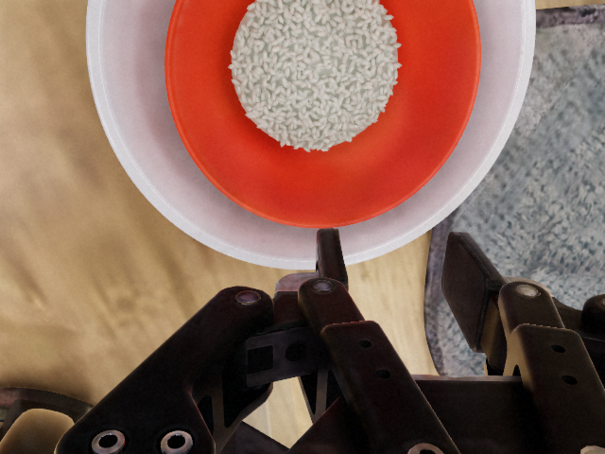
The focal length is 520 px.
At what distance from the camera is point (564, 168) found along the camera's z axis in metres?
0.256

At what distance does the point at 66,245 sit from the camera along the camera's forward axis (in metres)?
0.246

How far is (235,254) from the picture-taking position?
20.4 cm

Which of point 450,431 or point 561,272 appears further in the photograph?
point 561,272

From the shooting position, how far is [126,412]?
8.5 cm

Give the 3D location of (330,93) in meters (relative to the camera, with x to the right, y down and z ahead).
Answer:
(0.011, -0.054, 0.210)

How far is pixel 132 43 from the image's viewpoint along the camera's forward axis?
179 millimetres

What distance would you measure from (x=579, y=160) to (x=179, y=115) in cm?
19.6

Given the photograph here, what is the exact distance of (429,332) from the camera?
29.2 centimetres

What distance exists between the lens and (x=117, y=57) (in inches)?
6.86

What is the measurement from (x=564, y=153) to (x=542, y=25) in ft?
0.205

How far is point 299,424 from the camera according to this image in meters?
0.313

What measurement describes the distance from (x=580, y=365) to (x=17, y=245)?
0.237 m

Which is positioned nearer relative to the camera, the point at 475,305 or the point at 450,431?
the point at 450,431

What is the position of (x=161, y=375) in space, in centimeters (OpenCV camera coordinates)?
(-2.6, 2.7, 9.4)

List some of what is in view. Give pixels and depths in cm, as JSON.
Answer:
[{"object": "rice", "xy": [315, 74], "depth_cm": 20.3}]

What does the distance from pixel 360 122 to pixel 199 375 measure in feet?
0.473

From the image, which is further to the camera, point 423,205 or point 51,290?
point 51,290
